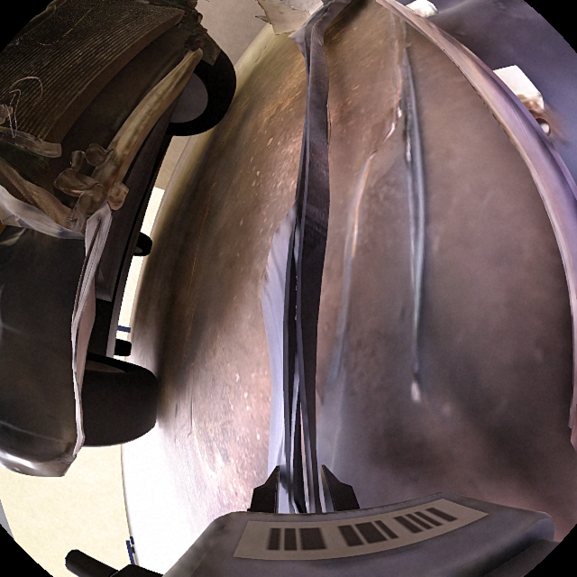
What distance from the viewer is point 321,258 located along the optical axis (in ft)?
0.529

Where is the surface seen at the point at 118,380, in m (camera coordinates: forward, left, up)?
(0.511, 0.421, -0.227)

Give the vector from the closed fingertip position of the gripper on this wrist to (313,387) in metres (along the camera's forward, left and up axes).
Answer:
(0.002, -0.006, 0.058)

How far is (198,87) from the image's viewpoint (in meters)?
0.893

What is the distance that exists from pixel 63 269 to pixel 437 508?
432mm

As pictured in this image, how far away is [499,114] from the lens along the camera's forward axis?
0.077m

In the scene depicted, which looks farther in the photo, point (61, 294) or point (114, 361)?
point (114, 361)

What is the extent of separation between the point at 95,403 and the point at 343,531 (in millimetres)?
643

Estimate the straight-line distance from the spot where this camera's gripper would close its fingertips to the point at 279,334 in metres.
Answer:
0.089

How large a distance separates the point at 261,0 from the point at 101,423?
1.261 meters

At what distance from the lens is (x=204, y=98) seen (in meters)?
0.961

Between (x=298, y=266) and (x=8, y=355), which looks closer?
(x=298, y=266)

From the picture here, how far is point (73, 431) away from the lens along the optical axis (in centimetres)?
23.6

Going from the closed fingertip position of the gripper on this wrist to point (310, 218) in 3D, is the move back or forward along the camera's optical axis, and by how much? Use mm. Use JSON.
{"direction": "forward", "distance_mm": 25}

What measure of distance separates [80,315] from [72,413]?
17.9cm

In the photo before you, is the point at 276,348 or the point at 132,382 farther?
the point at 132,382

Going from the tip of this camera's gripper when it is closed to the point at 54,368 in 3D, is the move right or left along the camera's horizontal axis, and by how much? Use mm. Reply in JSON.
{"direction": "left", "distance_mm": 344}

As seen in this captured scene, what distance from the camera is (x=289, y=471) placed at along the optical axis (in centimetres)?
11.4

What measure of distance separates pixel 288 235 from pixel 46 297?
360 mm

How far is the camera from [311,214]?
0.161 m

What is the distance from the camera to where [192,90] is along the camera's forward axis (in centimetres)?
90.5

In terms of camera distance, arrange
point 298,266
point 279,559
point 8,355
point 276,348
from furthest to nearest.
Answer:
1. point 8,355
2. point 276,348
3. point 298,266
4. point 279,559

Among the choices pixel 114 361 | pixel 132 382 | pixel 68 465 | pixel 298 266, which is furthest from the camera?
pixel 114 361

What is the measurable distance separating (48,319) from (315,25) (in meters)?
0.627

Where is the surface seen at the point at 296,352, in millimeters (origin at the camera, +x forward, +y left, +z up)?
(144, -4, -37)

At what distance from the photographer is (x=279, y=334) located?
6.51 inches

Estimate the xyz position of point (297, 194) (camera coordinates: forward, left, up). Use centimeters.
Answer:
(17.4, -0.7, 6.7)
